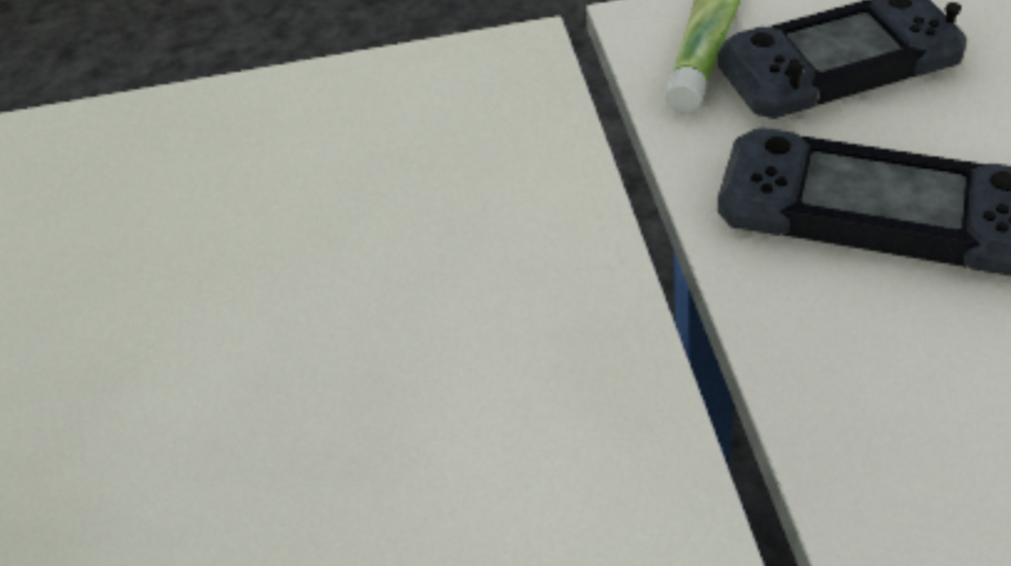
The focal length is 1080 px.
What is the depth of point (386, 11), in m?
2.22
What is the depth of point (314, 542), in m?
0.57
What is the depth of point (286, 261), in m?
0.71
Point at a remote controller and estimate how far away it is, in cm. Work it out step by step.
Pixel: (830, 53)
Endpoints: (730, 83), (956, 21)
Size in pixels = sqrt((956 - 730)**2 + (83 - 21)**2) = 234 px
True size ~ 17.7 cm
Distance from the camera = focal length * true size / size in pixels = 1080 * 17.7 / 234 = 81.7 cm
